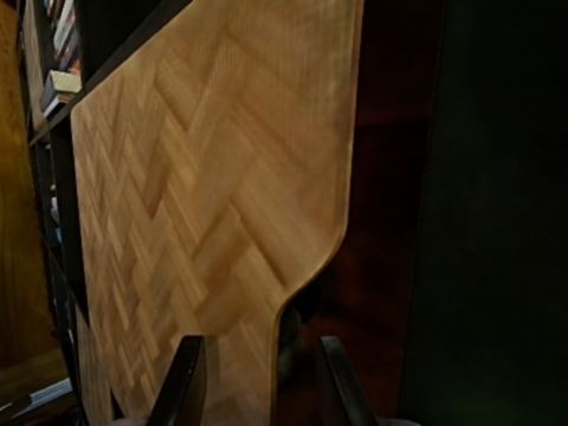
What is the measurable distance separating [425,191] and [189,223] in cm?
8.4

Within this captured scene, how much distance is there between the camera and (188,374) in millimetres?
65

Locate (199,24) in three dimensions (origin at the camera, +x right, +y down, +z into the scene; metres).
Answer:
(-0.031, -0.068, 0.089)

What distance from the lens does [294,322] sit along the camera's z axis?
28.4cm

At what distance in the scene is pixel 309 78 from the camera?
0.062 meters

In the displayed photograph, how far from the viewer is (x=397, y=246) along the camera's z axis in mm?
383

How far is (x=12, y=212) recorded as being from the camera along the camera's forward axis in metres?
0.937

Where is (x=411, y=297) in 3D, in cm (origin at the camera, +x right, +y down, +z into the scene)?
(3.1, 2.1, 6.9)

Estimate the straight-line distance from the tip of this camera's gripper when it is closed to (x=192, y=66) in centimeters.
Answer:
10.8

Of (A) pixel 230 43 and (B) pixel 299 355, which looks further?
(B) pixel 299 355

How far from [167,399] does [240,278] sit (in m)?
0.038

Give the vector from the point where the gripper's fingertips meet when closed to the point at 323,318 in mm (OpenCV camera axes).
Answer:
(70, 123, 343)

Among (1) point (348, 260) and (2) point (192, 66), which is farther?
(1) point (348, 260)

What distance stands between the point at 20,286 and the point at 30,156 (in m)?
0.556

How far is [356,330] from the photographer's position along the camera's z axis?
0.405m

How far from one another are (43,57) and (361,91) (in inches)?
24.93

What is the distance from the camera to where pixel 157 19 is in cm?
14.1

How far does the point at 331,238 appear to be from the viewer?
6.2 cm

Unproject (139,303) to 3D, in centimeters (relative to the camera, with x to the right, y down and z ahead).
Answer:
(-9.5, 5.9, 15.8)

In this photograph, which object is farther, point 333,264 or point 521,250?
point 333,264

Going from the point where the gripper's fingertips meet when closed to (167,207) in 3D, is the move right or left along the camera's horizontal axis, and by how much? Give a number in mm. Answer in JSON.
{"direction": "left", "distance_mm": 48}

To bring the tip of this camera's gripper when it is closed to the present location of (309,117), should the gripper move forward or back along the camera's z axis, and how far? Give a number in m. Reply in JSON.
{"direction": "back", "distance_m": 0.024}

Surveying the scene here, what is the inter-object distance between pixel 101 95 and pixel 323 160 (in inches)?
7.69

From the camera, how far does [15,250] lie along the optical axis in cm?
95.9

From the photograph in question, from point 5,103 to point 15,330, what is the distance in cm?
94.3

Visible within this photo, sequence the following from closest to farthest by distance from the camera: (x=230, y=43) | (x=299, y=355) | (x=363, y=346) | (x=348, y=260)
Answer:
(x=230, y=43) → (x=299, y=355) → (x=363, y=346) → (x=348, y=260)

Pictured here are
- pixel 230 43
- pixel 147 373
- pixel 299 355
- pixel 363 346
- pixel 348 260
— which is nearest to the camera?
pixel 230 43
